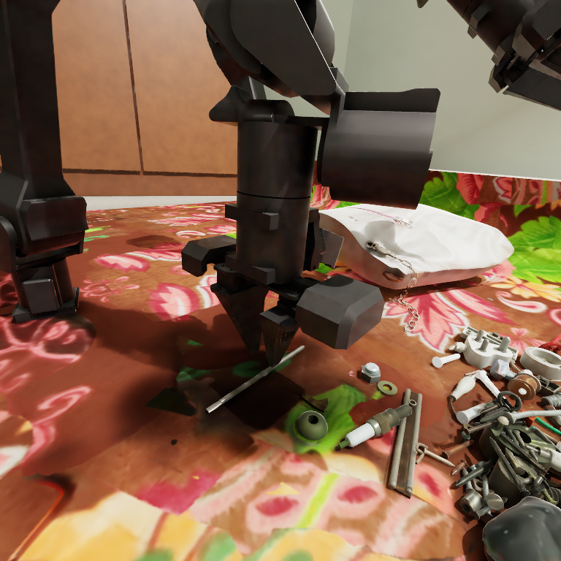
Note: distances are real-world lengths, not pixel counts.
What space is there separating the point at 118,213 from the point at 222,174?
653 mm

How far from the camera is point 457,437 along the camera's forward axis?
9.62 inches

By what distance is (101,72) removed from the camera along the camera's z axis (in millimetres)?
1084

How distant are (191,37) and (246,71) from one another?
4.451 ft

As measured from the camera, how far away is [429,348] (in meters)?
0.360

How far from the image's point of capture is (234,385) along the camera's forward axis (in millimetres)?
281

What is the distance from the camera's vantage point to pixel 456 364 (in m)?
0.334

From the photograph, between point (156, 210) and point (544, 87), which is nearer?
point (544, 87)

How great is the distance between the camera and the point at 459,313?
17.78 inches

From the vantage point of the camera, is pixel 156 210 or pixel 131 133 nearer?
pixel 156 210

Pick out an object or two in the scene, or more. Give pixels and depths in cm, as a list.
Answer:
- white puffy sack (378, 257): 46.4 cm
- copper-brown spool (523, 385): 28.4 cm
- thin metal rod (214, 407): 25.1 cm
- grooved metal strip (397, 478): 20.5 cm

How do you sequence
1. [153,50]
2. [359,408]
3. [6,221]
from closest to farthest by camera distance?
[359,408]
[6,221]
[153,50]

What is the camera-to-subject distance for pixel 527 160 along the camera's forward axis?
1.298 metres

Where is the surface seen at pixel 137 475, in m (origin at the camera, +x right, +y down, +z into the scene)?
(-0.096, 0.132, 0.198)

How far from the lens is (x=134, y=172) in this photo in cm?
126.7

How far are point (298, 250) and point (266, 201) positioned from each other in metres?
0.046

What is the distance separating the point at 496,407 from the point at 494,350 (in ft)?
0.344

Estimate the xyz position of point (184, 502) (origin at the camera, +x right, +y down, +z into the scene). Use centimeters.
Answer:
(-6.1, 14.0, 18.6)
